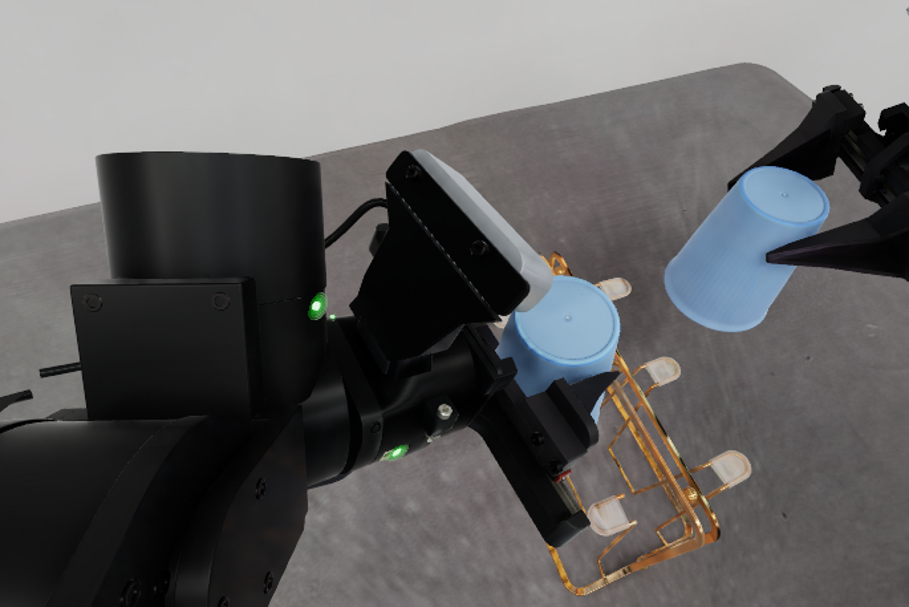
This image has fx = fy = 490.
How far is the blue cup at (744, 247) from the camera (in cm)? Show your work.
Actual span ~ 12.6 cm
Edge pixels: (695, 322), (795, 171)
Span in pixels = sqrt((795 - 695)**2 + (322 - 171)**2) = 181 px
Distance from the camera = focal length * actual span / span in pixels = 490 * 12.6 / 181 = 34.1 cm
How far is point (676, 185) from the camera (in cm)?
71.6
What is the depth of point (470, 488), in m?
0.46
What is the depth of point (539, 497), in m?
0.19
